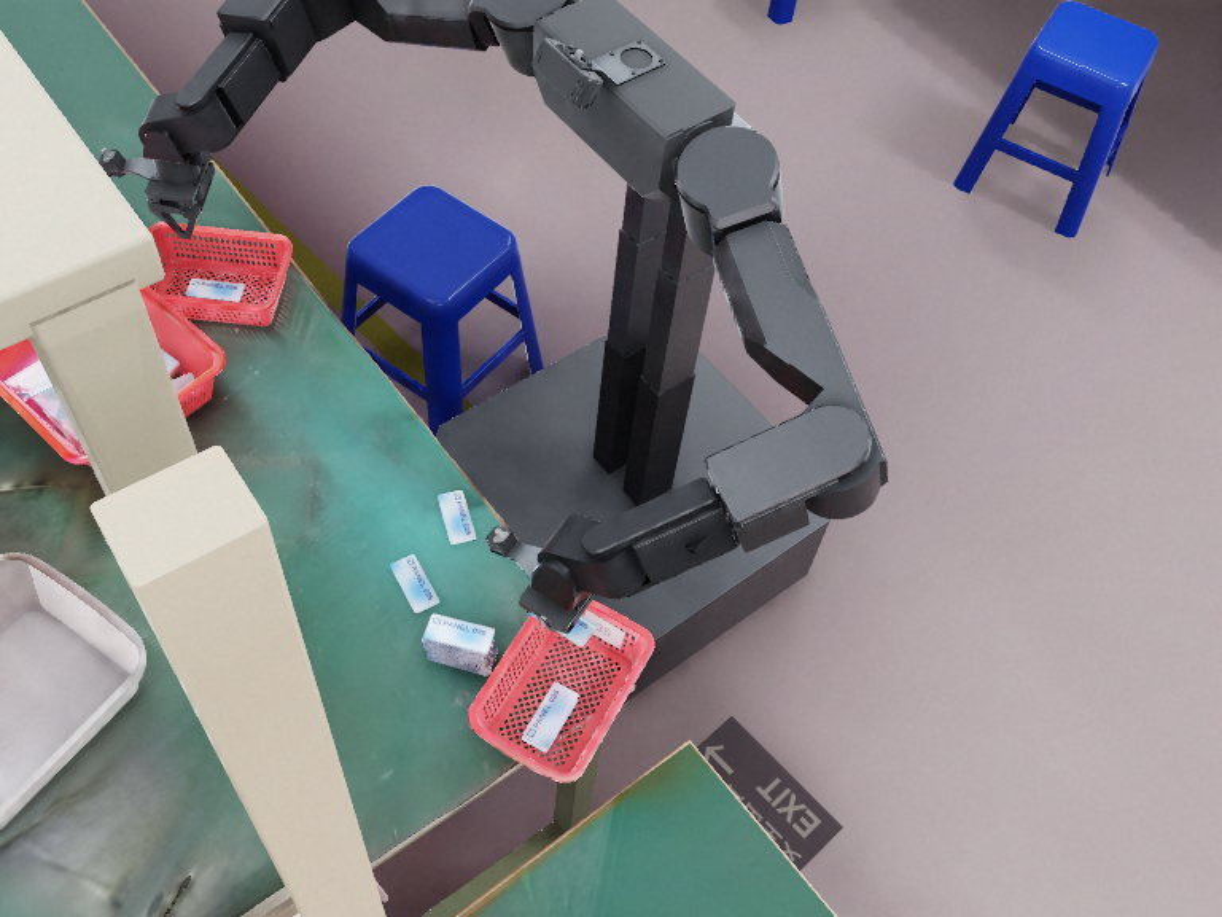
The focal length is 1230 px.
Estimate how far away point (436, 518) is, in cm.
169.0
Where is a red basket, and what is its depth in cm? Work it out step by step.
Position in the image: (260, 311)
Opposite edges: (211, 321), (221, 227)
Size in the image = sqrt((221 - 211)^2 + (321 - 227)^2) = 95 px
True size ≈ 15.1 cm
Depth = focal length * true size / size in the image = 1230 * 15.1 / 95 = 195.5 cm
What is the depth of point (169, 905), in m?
1.378
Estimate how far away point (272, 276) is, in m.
1.913
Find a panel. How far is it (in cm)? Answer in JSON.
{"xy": [419, 597], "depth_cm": 161.6}
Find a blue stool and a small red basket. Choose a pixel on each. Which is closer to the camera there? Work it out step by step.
Blue stool: at (455, 255), depth ≈ 238.5 cm
Small red basket: at (613, 694), depth ≈ 155.9 cm
Comparison: 155.9 < 238.5
Closer: small red basket
